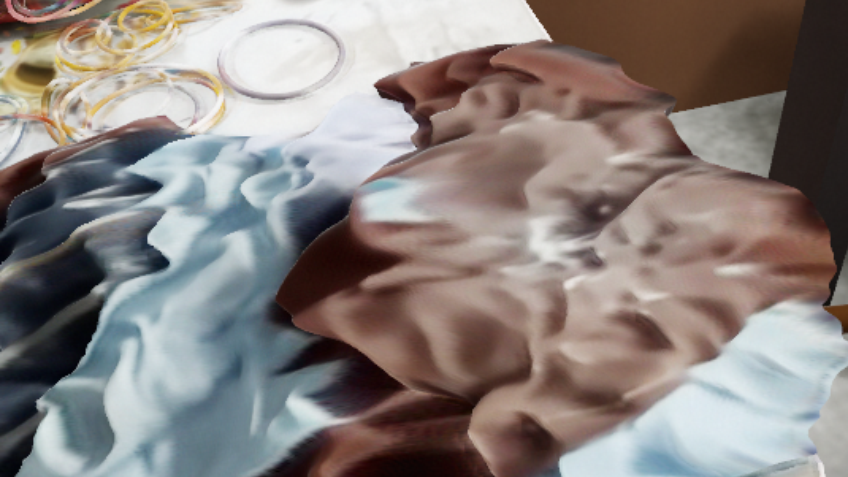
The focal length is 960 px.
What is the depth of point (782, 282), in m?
0.258
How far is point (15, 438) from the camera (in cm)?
22.2
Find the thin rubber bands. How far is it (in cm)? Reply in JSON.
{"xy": [54, 124], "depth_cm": 31.9}
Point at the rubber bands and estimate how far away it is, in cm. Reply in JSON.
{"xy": [157, 83], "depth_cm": 33.8}
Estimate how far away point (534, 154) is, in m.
0.288
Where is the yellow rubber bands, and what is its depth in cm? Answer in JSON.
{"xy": [64, 41], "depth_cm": 35.8}
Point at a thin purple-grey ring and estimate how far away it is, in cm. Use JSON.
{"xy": [248, 91], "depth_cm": 33.2}
